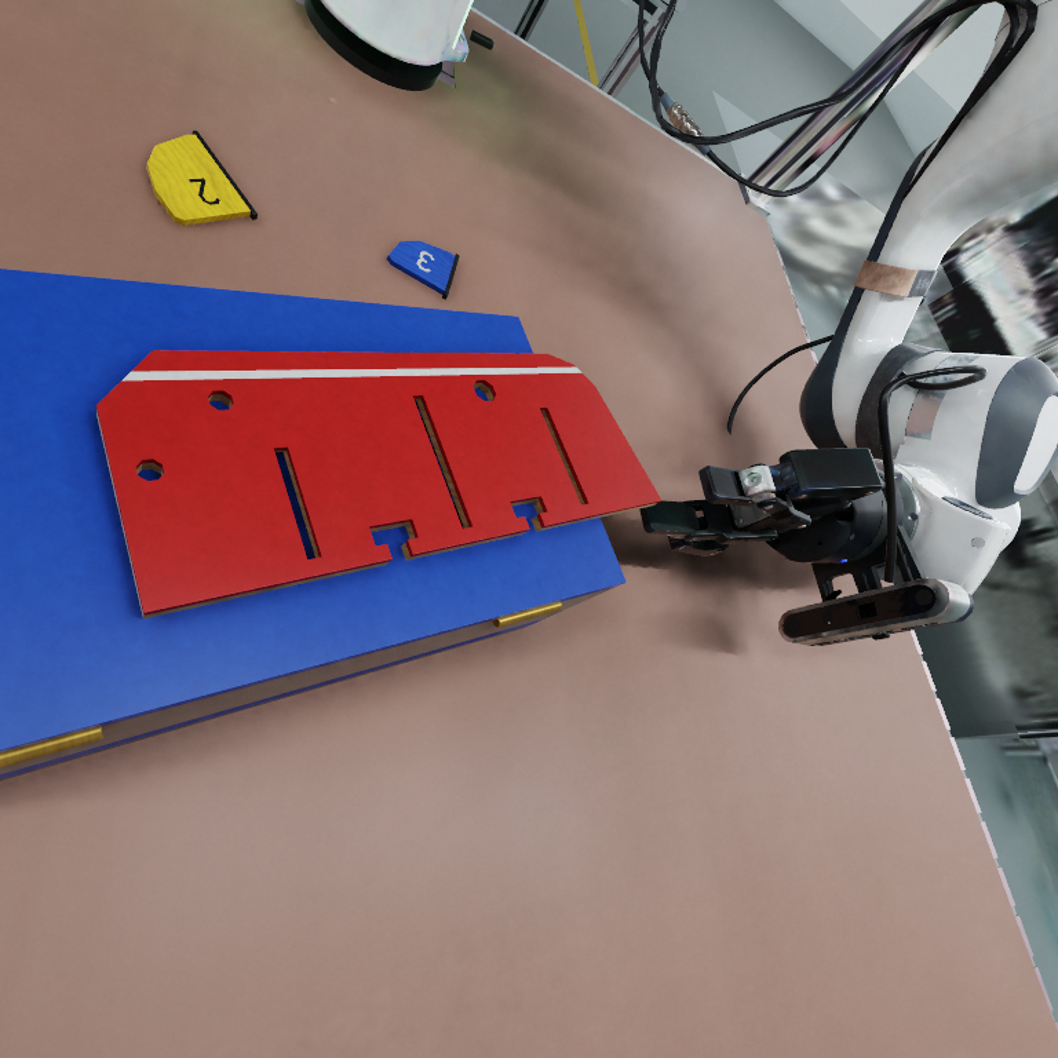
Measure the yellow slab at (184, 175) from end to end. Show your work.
Actual size ~ 6.6 cm
Endpoints: (161, 143), (217, 220)
Apparent size = sqrt((217 - 161)**2 + (220 - 143)**2) = 95 px
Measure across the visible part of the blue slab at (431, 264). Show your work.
Actual size ~ 5.1 cm
Endpoints: (399, 243), (453, 278)
Apparent size = sqrt((453 - 399)**2 + (278 - 243)**2) = 64 px
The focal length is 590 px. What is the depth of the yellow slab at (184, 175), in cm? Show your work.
Depth = focal length * actual size / apparent size = 590 * 6.6 / 95 = 41.0 cm
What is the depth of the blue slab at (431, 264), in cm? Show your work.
Depth = focal length * actual size / apparent size = 590 * 5.1 / 64 = 47.0 cm
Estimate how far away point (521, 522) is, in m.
0.289
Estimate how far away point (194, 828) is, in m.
0.271
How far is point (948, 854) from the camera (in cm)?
53.4
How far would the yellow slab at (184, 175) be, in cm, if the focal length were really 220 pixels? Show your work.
Depth = focal length * actual size / apparent size = 220 * 6.6 / 95 = 15.3 cm
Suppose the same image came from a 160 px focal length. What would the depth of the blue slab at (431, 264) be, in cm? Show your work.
Depth = focal length * actual size / apparent size = 160 * 5.1 / 64 = 12.8 cm
